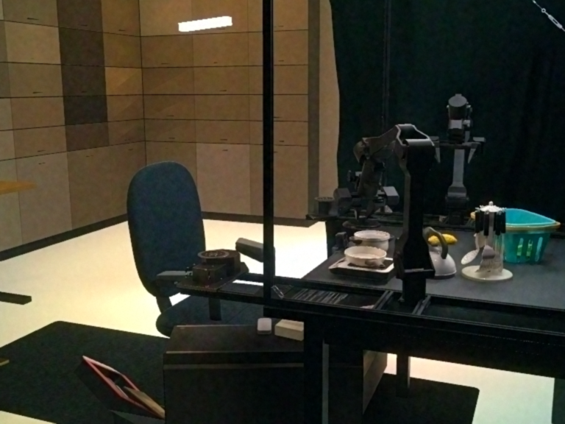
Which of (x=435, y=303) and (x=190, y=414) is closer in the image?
(x=435, y=303)

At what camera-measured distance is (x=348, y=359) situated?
1717 mm

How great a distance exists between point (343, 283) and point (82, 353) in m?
1.90

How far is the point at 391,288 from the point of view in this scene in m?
1.73

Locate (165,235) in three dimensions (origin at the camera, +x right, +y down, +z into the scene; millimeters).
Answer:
(-429, 87, 2368)

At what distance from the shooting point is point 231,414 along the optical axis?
5.673 ft

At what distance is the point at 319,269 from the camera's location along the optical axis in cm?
190.2

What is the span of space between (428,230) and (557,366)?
0.57 meters

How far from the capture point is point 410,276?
1570 millimetres

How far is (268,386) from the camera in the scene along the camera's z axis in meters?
1.72

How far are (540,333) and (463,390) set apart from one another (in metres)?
1.54

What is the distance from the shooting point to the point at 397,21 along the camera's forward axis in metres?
2.56

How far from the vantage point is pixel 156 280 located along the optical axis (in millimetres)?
2305

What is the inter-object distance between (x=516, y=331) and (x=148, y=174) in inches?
55.29

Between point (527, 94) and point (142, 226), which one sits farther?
point (527, 94)

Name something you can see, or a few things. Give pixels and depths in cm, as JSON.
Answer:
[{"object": "teal basket", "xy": [535, 229], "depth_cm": 187.3}, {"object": "pan", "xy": [371, 255], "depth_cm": 188.0}, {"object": "kitchen utensil", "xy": [499, 229], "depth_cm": 177.1}]

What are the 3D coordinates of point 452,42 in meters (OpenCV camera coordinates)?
(0.650, -0.650, 2.482)

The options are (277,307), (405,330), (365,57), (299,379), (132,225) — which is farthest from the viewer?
(365,57)
